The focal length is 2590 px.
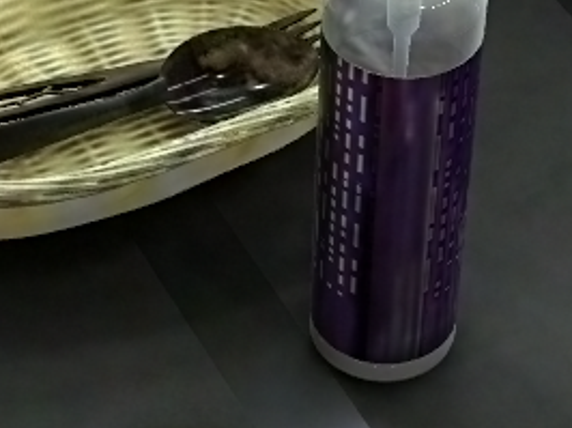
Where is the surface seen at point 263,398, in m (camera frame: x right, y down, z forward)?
(-0.007, 0.058, 0.812)

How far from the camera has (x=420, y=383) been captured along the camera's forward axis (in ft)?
2.68

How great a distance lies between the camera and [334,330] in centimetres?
80.7

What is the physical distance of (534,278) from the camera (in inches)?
33.51

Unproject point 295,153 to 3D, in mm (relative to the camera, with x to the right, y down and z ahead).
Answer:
(3, -21, 890)

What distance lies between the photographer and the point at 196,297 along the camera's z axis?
0.84 metres

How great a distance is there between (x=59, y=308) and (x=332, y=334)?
0.09 m

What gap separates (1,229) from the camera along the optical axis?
0.83m

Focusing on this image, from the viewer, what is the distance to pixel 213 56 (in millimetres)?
896

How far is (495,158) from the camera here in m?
0.89

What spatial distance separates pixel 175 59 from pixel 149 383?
0.13 m

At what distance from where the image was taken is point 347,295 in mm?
792
